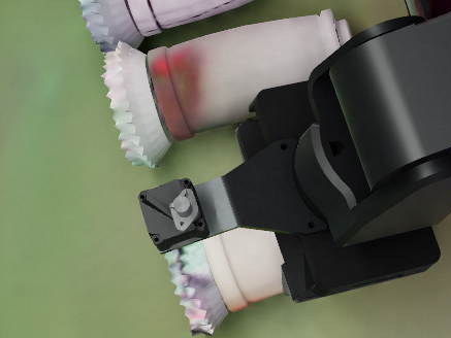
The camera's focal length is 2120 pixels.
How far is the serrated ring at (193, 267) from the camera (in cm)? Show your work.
Actual size ≈ 1.9 cm
Edges: (181, 297), (215, 284)
Size in pixels = √((215 − 181)² + (297 − 284)²) = 36 px
Distance = focal length × actual size / size in pixels = 2120 × 1.9 / 36 = 111.9 cm
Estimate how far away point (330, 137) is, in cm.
94.8
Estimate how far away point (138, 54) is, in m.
1.103
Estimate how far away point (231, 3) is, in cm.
111.3
